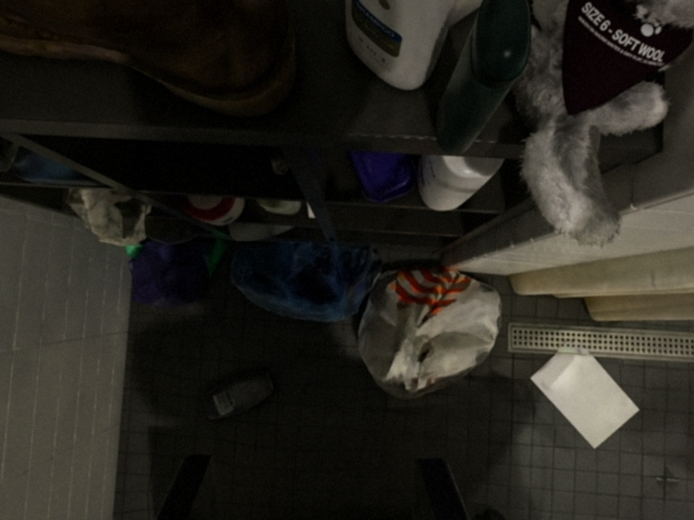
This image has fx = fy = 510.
**Question:** Is pixel (256, 66) left or right of the robot hand?
**Answer:** Looks like left.

**Question:** How far in front of the end effector tip, along its axis, is pixel (187, 136) (cm)?
**Answer:** Still 30.0 centimetres.

**Question:** how far left-right is pixel (187, 136) relative to the hand
I need it in cm.
**Answer:** 10.5 centimetres to the left to line up with pixel (187, 136).

**Question:** Find the distance between pixel (256, 66) and the camera. I need it in cm.
**Answer:** 31.4 centimetres, roughly.

**Question:** Given the wrist camera frame, should the end effector be moved up or down to point directly at pixel (187, 136)?
**Answer:** Go up.

